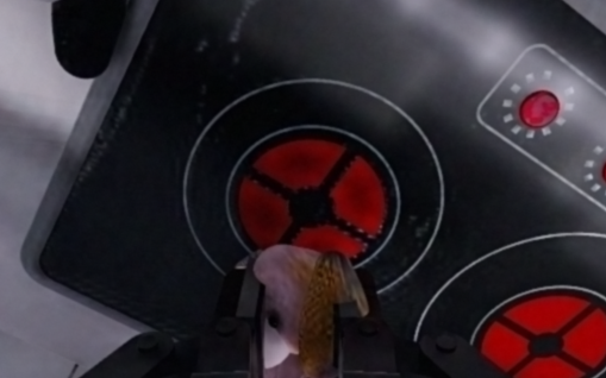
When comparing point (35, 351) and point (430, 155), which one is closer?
point (430, 155)

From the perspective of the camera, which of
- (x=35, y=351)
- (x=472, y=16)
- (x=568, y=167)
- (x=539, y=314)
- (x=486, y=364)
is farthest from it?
(x=35, y=351)

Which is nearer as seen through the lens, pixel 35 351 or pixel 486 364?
pixel 486 364

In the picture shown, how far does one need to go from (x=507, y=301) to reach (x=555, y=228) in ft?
0.114

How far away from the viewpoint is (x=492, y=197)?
0.621 feet

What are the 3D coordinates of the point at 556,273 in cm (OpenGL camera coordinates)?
(9.4, -3.2, -20.3)

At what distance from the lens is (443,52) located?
0.550ft

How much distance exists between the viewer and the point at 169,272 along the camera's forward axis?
0.695 feet

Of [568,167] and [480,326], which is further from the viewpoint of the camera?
[480,326]

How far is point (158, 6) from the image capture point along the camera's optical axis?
16.6cm

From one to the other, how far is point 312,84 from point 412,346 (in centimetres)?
8.5

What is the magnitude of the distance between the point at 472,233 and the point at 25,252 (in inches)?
6.60

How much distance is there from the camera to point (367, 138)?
18.2cm

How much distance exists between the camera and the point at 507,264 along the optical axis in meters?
0.202

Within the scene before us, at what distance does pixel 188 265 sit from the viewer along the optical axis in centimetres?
21.0

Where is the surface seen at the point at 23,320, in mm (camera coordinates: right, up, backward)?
(-120, -56, -233)

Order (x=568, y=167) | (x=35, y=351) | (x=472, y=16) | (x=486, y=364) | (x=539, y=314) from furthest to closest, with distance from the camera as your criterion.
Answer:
(x=35, y=351), (x=539, y=314), (x=568, y=167), (x=472, y=16), (x=486, y=364)

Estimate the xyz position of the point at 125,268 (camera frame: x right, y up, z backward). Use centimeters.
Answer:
(-6.9, -3.1, -21.2)

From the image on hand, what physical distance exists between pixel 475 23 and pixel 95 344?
0.646ft

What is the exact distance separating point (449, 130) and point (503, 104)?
1.8cm

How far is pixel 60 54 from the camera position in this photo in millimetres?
152

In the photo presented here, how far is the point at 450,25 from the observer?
6.46 inches
